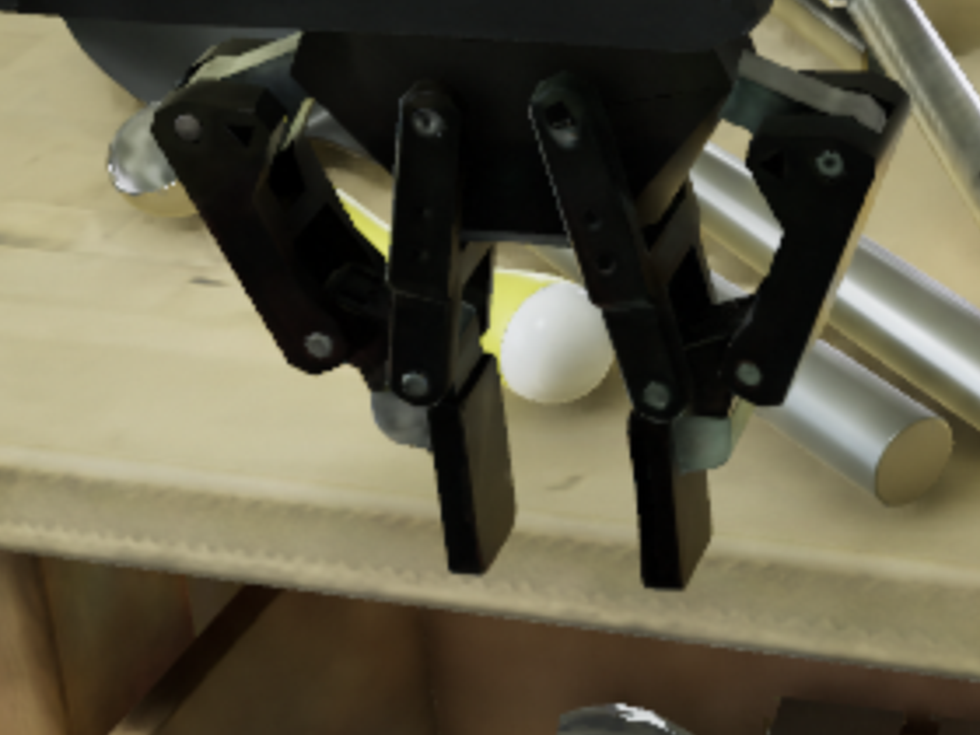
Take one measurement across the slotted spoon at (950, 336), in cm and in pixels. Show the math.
Physical size ≈ 2.2 cm
Opposite edges: (917, 387), (972, 304)
Apparent size = √((972 − 917)² + (387 − 304)²) = 100 px
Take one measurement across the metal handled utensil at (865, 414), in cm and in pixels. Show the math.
Physical size ≈ 2.2 cm
Opposite edges: (829, 468), (888, 382)
Apparent size = √((888 − 829)² + (468 − 382)²) = 104 px
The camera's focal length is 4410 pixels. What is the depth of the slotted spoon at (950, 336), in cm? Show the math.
Distance = focal length × physical size ÷ apparent size = 4410 × 2.2 ÷ 100 = 97.0 cm
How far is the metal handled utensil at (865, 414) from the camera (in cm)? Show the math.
Distance = focal length × physical size ÷ apparent size = 4410 × 2.2 ÷ 104 = 93.3 cm
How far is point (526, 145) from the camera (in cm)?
78.4
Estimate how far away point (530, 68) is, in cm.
77.7
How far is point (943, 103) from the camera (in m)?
1.067
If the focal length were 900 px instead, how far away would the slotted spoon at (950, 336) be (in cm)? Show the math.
Distance = focal length × physical size ÷ apparent size = 900 × 2.2 ÷ 100 = 19.8 cm
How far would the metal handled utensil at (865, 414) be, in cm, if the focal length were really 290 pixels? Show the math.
Distance = focal length × physical size ÷ apparent size = 290 × 2.2 ÷ 104 = 6.1 cm
